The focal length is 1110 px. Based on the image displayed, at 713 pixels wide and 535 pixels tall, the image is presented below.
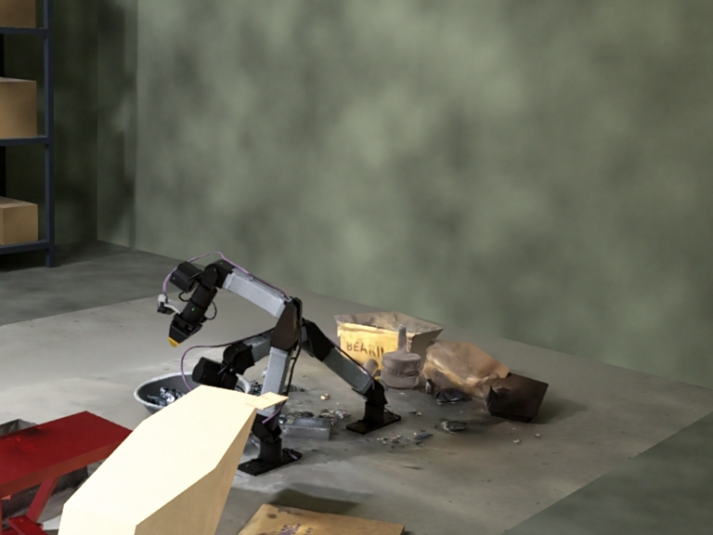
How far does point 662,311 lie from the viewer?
13.325ft

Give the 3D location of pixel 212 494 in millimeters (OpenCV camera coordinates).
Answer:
(-302, 474, 2327)

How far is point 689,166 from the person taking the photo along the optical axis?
154.58 inches

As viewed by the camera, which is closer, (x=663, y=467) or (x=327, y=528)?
(x=327, y=528)

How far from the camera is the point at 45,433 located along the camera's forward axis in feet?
8.269

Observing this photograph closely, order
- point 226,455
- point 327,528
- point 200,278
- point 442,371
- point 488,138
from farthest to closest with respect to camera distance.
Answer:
point 488,138 > point 442,371 > point 200,278 > point 327,528 > point 226,455

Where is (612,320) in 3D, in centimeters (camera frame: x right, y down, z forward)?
(96.3, 20.1, 419.5)

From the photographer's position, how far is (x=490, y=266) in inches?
177.59

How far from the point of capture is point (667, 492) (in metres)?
3.030

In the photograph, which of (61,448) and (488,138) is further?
(488,138)

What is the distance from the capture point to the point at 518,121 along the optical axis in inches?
170.95

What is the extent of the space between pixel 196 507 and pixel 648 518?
1243mm

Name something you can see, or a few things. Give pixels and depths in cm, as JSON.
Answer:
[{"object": "dark angular fragment", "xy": [521, 405], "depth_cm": 355.8}, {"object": "torn carton", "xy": [448, 361], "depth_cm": 382.7}, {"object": "grey metal block", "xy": [299, 424], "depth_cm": 330.9}]

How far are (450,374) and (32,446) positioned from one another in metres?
1.701

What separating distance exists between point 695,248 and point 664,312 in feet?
0.880

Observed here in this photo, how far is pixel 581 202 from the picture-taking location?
4.213 metres

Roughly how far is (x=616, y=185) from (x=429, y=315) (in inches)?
40.84

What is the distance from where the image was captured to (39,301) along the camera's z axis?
473.4 cm
